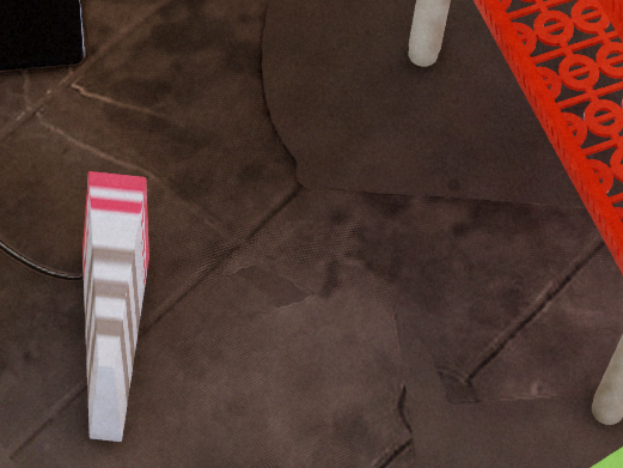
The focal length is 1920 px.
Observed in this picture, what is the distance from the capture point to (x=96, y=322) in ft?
3.372

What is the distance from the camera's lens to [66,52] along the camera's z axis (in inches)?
48.30

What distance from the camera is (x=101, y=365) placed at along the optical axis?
1.013 metres

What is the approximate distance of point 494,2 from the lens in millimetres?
1078

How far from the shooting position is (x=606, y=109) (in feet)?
3.678

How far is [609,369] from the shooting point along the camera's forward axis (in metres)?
1.086

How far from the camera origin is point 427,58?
1.235 metres

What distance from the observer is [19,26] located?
1.234 meters
